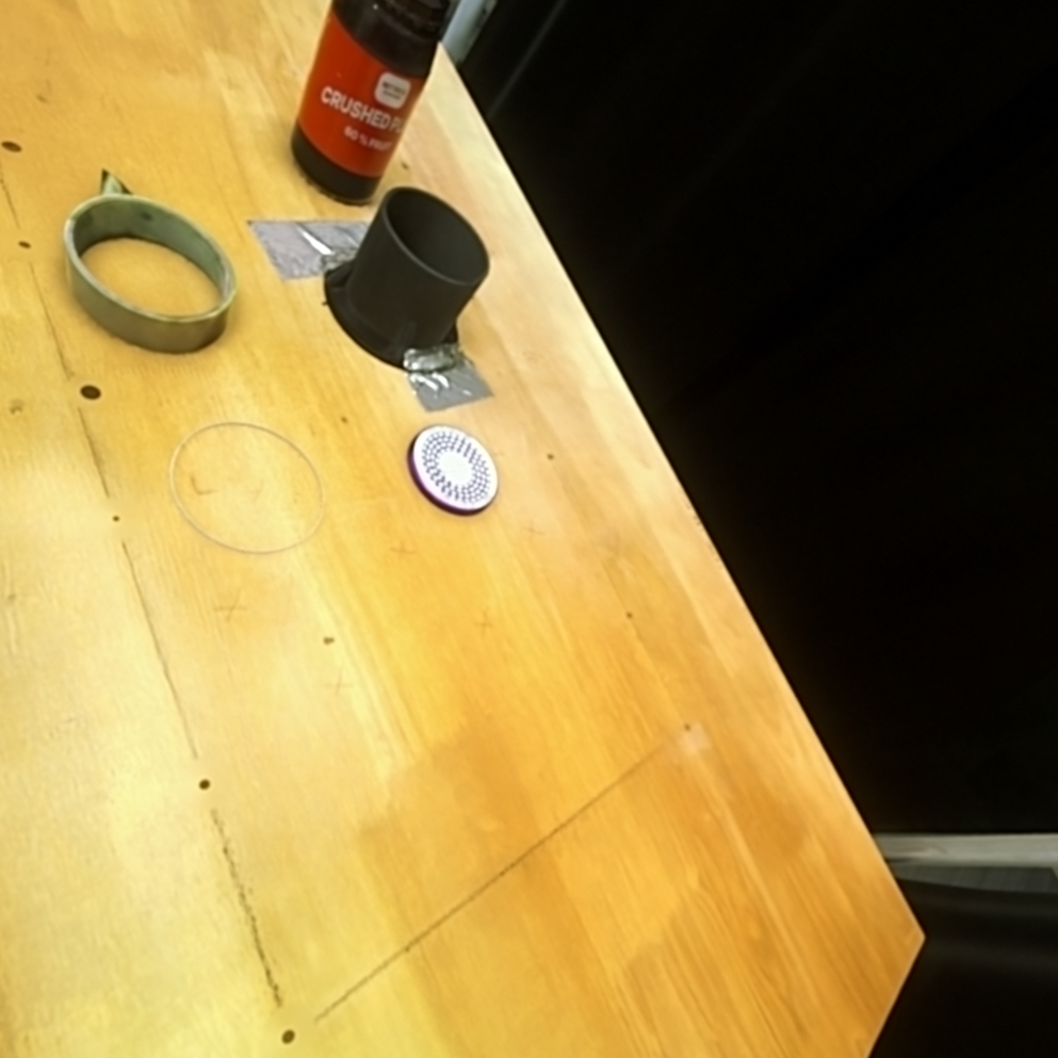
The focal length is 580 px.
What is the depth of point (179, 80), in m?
0.404
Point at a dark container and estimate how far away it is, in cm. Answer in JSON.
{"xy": [377, 17], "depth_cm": 34.7}
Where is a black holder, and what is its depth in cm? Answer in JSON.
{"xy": [430, 274], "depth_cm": 35.4}
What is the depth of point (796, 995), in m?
0.368
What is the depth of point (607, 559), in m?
0.439
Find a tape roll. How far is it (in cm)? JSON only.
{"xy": [178, 337], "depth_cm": 30.9}
